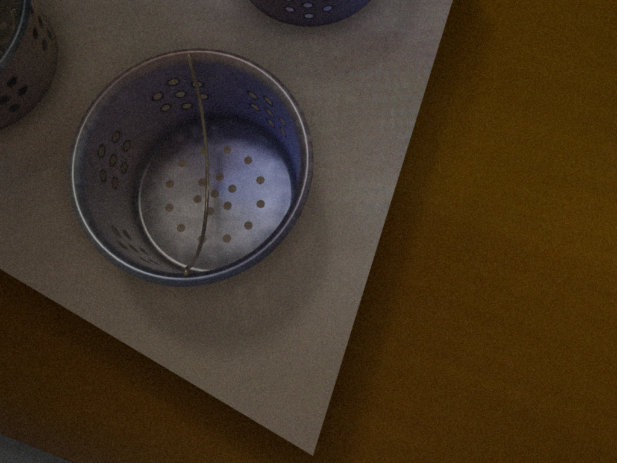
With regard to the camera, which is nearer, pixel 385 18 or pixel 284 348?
pixel 284 348

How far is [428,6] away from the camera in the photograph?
0.217 m

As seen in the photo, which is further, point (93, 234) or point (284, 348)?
point (284, 348)

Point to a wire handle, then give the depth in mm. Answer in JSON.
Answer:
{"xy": [198, 249], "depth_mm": 178}

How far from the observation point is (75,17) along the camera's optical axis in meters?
0.225

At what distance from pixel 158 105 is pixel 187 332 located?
0.078 m

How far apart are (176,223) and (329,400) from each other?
0.080 metres

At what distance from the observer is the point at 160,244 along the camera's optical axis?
203mm

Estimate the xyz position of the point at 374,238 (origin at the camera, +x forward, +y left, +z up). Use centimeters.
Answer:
(19.9, -2.3, -0.2)

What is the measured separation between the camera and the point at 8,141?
0.216 m

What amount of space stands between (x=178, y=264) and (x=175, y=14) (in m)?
0.098

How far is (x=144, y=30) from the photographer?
8.74 inches

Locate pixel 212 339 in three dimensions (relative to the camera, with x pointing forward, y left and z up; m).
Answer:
(0.196, 0.033, -0.037)

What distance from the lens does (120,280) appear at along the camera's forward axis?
0.202 m

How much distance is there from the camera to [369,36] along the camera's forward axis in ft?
0.707

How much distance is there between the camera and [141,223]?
20.5 cm

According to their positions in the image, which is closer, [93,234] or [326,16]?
[93,234]

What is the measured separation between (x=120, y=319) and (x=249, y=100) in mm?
87
